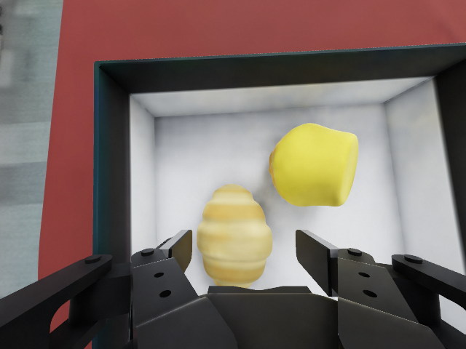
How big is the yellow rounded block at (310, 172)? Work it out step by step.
Real size ≈ 6.0 cm
Edges: (304, 206), (320, 125)
Size in pixels = √((320 - 304)² + (206 - 125)²) = 83 px
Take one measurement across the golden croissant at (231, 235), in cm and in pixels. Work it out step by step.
Real size ≈ 6.1 cm
Edges: (196, 232), (272, 239)
Size in pixels = √((272 - 196)² + (239 - 232)²) = 76 px
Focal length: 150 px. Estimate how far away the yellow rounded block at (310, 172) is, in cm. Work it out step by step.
Depth = focal length × real size / size in pixels = 150 × 6.0 / 83 = 10.8 cm
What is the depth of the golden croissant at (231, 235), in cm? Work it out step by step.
Depth = focal length × real size / size in pixels = 150 × 6.1 / 76 = 12.0 cm
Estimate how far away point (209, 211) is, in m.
0.127
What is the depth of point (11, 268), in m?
0.866
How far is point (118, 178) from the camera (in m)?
0.102
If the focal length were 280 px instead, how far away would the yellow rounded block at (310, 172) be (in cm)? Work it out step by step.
Depth = focal length × real size / size in pixels = 280 × 6.0 / 83 = 20.2 cm
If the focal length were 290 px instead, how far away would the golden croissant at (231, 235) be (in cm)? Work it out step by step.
Depth = focal length × real size / size in pixels = 290 × 6.1 / 76 = 23.3 cm
